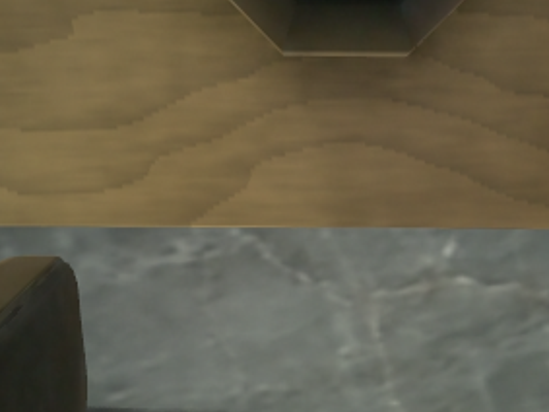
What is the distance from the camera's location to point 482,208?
0.493 feet

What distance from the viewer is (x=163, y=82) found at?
0.495 feet

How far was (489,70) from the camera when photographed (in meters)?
0.150

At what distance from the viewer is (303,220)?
151mm

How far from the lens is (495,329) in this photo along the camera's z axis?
8.12 inches

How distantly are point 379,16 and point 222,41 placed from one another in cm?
3.2

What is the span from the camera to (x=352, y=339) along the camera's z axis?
8.12 inches

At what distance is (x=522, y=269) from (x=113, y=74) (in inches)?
3.15

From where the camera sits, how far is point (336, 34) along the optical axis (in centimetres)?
12.4

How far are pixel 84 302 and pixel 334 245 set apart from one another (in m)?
0.037

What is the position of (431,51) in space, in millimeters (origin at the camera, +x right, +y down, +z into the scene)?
(17, -16, 150)

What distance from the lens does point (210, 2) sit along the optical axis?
0.494 feet

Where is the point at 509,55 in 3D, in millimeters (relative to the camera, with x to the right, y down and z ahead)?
(25, -16, 150)

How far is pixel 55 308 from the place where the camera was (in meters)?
0.102

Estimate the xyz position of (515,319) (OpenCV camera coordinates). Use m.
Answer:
(0.035, 0.017, 0.206)

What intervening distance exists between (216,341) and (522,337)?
0.148 ft
